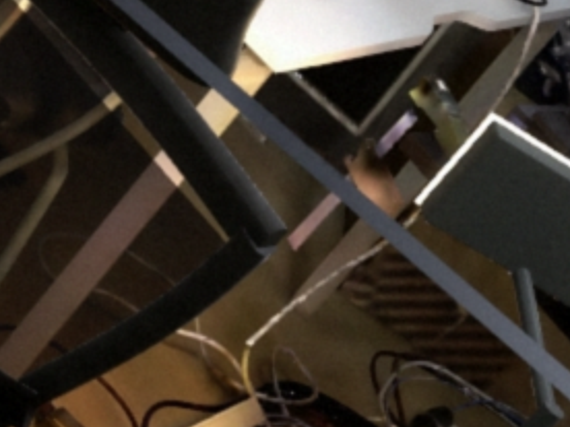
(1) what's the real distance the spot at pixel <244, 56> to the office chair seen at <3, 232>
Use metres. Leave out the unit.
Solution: 1.01
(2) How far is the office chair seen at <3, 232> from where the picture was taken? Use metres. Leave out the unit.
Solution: 2.60
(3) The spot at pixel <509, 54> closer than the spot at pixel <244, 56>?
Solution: no
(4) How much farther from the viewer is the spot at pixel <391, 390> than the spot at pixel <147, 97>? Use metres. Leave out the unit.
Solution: 2.30
